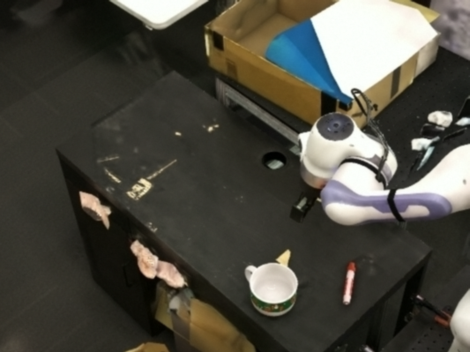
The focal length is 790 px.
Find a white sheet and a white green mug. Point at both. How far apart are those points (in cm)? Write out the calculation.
White sheet: at (387, 39), depth ≈ 226.8 cm
White green mug: at (278, 288), depth ≈ 206.3 cm
Gap in the image plane ≈ 76.2 cm
Depth gap = 226.8 − 206.3 = 20.5 cm
Straight-line distance = √(gap in the image plane² + depth gap²) = √(76.2² + 20.5²) = 78.9 cm
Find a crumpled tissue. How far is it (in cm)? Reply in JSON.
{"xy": [419, 142], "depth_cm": 225.3}
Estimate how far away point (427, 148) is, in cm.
224.3
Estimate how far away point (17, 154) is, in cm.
350.7
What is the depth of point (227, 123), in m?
2.489
